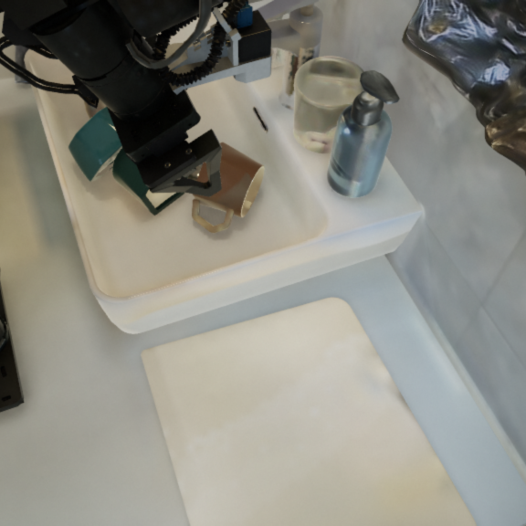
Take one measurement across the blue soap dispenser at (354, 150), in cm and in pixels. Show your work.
Physical size ≈ 6.5 cm
Edges: (332, 146), (385, 157)
Apparent size = sqrt((385 - 332)^2 + (157 - 146)^2) = 54 px
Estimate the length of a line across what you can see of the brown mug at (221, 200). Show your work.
Physical size ≈ 11.7 cm
Edges: (206, 229), (246, 155)
Apparent size = sqrt((246 - 206)^2 + (229 - 155)^2) = 84 px
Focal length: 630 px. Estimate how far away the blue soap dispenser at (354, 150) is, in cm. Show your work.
Depth = focal length * physical size / apparent size = 630 * 6.5 / 54 = 75.8 cm
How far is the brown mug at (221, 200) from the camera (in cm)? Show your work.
Depth = focal length * physical size / apparent size = 630 * 11.7 / 84 = 87.8 cm
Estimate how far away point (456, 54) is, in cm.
57.8
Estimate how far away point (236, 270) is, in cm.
75.4
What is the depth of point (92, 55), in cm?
43.5
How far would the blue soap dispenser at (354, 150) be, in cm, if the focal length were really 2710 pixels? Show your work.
Depth = focal length * physical size / apparent size = 2710 * 6.5 / 54 = 326.2 cm
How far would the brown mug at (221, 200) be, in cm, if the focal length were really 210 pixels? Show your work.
Depth = focal length * physical size / apparent size = 210 * 11.7 / 84 = 29.2 cm
